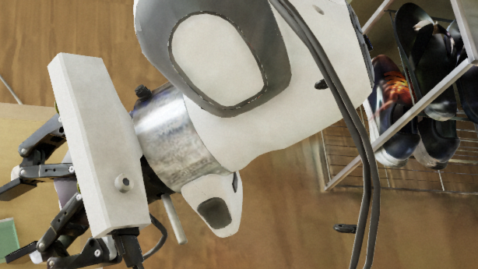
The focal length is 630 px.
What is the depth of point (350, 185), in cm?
171.7
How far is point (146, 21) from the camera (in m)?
0.382
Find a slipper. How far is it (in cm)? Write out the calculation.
Position in the image: (421, 32)
Edges: (402, 55), (452, 37)
Size in pixels = √((452 - 402)² + (55 - 37)²) = 53 px
Physical size ≈ 11.3 cm
Distance = focal length · physical size / size in pixels = 630 · 11.3 / 53 = 134.3 cm
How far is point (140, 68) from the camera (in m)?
1.670
